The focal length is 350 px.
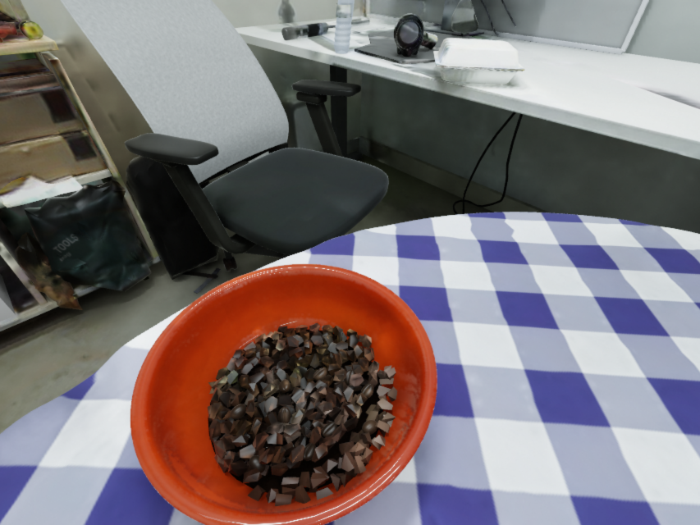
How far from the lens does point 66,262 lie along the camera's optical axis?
3.570 feet

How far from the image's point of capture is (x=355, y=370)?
0.234 m

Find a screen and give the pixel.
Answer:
[459,13]

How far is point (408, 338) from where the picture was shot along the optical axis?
22.2 cm

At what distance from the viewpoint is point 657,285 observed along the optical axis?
32.8 centimetres

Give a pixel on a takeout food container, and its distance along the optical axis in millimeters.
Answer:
(465, 67), 813 millimeters

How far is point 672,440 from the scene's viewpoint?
0.724ft

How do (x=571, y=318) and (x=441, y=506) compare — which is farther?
(x=571, y=318)

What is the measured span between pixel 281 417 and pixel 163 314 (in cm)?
122.3

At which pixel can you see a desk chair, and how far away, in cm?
[173, 76], 97.6 cm

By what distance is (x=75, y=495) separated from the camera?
7.86 inches

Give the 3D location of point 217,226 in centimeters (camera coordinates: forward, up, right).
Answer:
(89.1, 9.0, -33.0)

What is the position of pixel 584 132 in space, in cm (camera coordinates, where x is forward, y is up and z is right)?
(136.3, 50.6, 91.3)

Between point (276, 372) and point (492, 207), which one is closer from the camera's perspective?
point (276, 372)

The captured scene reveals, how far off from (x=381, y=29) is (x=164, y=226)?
118.8 centimetres

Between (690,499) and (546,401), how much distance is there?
0.267ft

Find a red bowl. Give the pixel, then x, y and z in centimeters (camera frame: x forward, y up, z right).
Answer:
(199, 482), at (17.3, -10.7, -7.3)

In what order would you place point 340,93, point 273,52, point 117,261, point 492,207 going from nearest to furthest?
point 340,93 < point 117,261 < point 273,52 < point 492,207

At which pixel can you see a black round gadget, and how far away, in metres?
(405, 34), 0.986 metres

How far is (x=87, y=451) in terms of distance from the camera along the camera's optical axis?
218 millimetres

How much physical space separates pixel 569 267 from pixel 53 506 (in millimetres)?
428

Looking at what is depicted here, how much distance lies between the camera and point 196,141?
0.820 meters

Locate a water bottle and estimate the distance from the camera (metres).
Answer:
(342, 47), 1.073 metres
